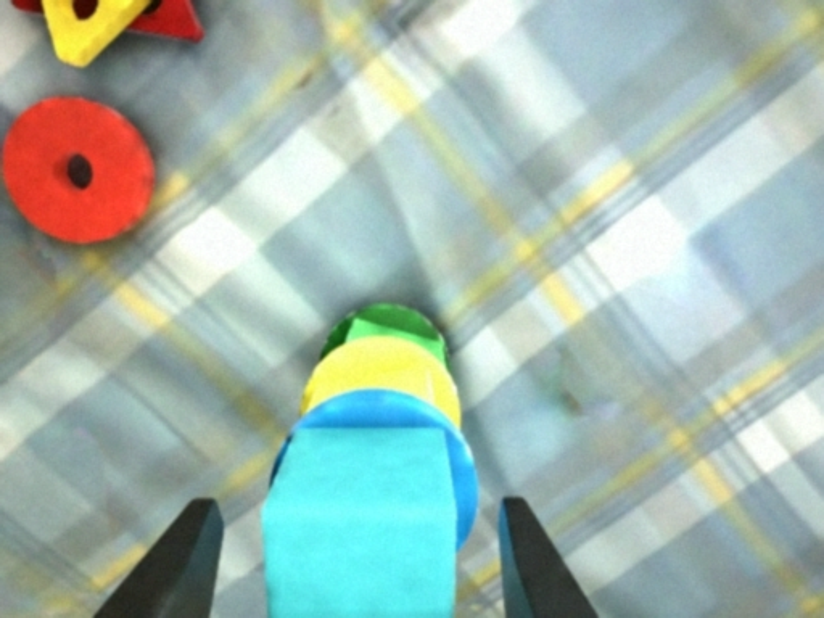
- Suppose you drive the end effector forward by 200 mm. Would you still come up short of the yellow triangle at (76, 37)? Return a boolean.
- False
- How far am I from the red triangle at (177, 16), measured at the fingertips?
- 150 mm
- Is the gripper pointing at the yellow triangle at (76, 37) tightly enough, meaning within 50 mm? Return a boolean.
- False
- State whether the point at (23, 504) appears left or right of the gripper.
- Left
